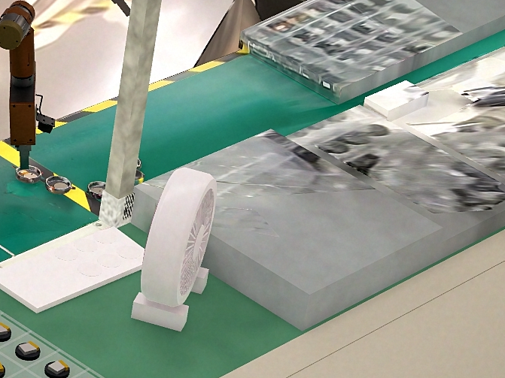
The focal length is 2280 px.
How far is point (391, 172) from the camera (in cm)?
423.3
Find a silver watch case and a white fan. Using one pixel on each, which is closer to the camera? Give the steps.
Silver watch case: at (34, 171), depth: about 411.0 cm
White fan: at (167, 285), depth: about 368.0 cm
Compare the depths: 368.0 < 411.0
Closer: white fan
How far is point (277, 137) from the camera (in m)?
4.21
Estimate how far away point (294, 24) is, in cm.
470.0
